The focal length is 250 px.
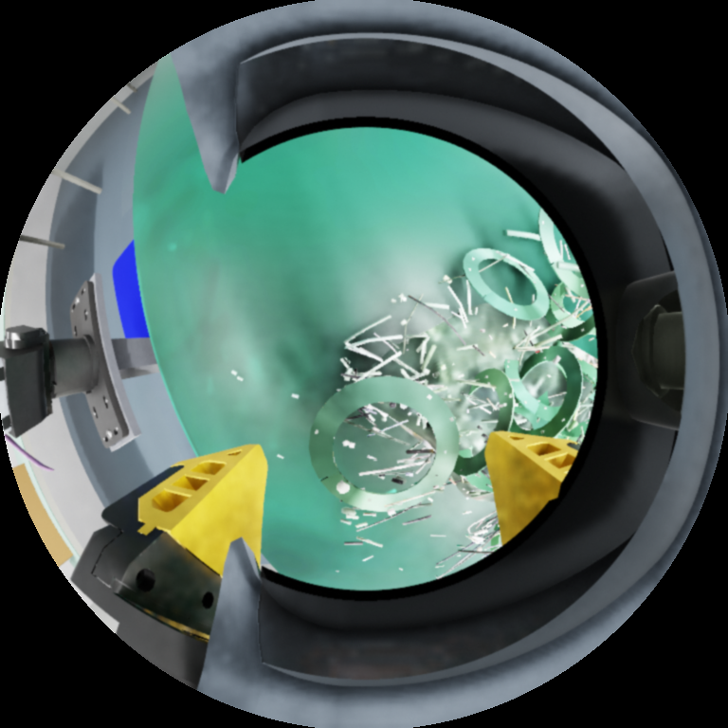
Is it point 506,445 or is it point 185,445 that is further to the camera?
point 185,445

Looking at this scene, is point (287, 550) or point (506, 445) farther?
point (287, 550)

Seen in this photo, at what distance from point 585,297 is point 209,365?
269mm

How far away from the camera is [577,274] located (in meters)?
0.136

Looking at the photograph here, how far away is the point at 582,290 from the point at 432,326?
10.5cm

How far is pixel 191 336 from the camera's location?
179 mm

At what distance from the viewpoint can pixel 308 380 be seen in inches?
7.02

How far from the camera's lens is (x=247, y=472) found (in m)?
0.081

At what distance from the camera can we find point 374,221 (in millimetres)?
165

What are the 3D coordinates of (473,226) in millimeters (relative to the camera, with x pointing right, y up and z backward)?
(84, 105, -161)

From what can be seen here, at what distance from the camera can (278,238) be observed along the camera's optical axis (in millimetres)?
169

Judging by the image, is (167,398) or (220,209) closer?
(220,209)

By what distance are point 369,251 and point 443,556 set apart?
0.924 ft

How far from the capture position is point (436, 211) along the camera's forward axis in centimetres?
16.2

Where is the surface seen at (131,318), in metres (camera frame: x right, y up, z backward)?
(-0.573, 0.113, -0.429)

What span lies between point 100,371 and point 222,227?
20.7cm

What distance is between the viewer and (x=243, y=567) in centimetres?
1.2
